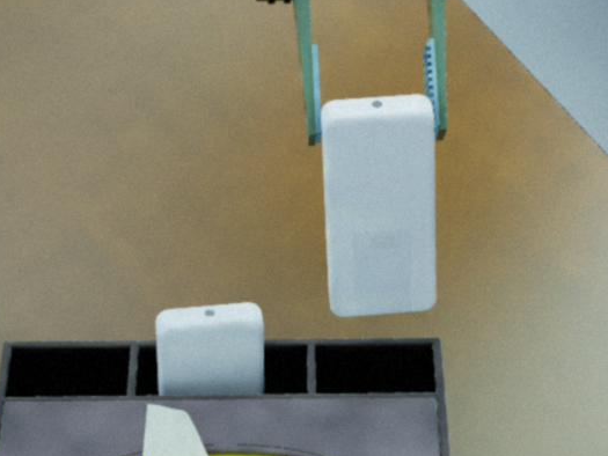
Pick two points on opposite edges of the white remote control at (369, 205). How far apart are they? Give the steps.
Real span ≈ 5.5 cm
Edge pixels: (325, 207), (435, 203)
Span in pixels = √((435 − 325)² + (207 − 203)²) = 110 px
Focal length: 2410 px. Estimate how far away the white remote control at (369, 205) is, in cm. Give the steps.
Depth = focal length × real span ÷ span in pixels = 2410 × 5.5 ÷ 110 = 120.5 cm
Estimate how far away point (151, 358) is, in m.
1.285
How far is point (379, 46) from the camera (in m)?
1.693
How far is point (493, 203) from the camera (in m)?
1.550
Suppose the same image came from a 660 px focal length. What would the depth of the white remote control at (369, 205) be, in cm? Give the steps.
Depth = focal length × real span ÷ span in pixels = 660 × 5.5 ÷ 110 = 33.0 cm
